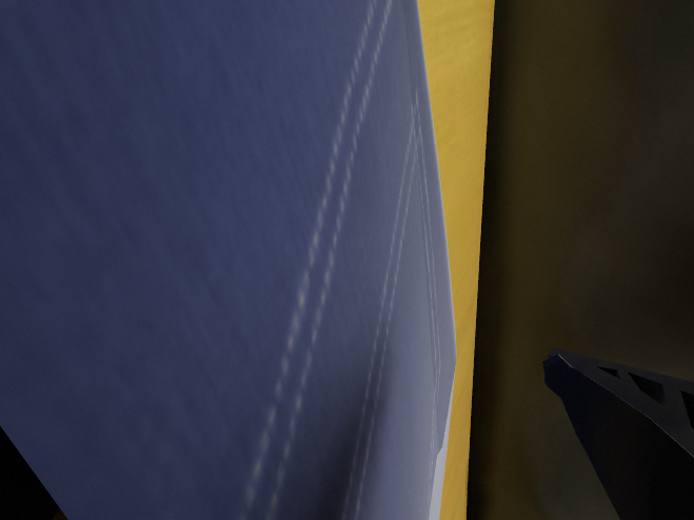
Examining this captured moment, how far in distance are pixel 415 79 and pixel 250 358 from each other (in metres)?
0.109

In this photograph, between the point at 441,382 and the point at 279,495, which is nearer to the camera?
the point at 279,495

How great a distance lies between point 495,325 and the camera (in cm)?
70.6

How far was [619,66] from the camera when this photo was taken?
1.837 ft

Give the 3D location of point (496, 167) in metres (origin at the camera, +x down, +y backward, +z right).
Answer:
(-0.089, -0.653, 0.144)

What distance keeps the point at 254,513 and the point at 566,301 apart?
61.8cm

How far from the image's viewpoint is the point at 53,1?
4.1 cm

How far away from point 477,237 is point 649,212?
15.8 centimetres

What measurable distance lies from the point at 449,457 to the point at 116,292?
2.083ft

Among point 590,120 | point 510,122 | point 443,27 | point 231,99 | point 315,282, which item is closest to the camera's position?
point 231,99

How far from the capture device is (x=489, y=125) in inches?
25.39

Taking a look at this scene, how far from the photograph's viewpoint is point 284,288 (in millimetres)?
77

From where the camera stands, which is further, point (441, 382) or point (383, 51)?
point (441, 382)

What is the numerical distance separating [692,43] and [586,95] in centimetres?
9.0

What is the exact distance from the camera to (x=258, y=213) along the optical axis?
70mm

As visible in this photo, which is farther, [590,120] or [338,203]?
[590,120]

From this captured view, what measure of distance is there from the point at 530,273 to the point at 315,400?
0.603 m

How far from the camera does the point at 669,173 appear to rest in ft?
1.851

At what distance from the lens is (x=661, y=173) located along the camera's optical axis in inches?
22.30

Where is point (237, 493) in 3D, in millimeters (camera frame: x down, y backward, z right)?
(23, -67, -11)

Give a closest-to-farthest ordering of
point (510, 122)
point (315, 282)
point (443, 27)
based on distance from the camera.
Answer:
point (315, 282) → point (443, 27) → point (510, 122)

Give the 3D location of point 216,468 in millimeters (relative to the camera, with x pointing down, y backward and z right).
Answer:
(19, -62, -12)

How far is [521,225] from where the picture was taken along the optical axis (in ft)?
2.145
